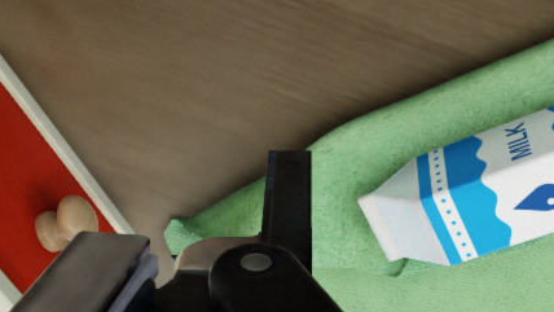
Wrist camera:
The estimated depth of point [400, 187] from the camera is 16.8 inches.
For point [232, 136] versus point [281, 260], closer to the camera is point [281, 260].
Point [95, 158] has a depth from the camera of 18.3 inches.
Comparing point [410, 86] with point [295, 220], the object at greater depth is point [410, 86].
